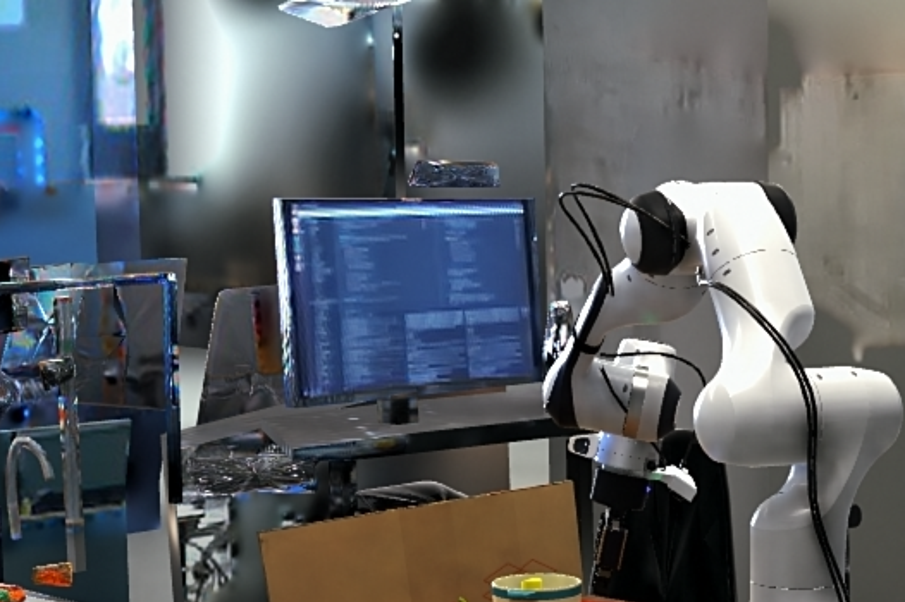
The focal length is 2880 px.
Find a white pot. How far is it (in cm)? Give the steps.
Position in the image: (553, 597)
Endpoints: (493, 601), (581, 601)
Size in the image = 581 - 493 = 88 px
Real size ≈ 11.9 cm
Distance = focal length × real size / size in the image = 2880 × 11.9 / 88 = 389.5 cm
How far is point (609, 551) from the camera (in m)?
3.911
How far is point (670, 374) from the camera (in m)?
3.894
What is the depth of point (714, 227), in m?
3.400
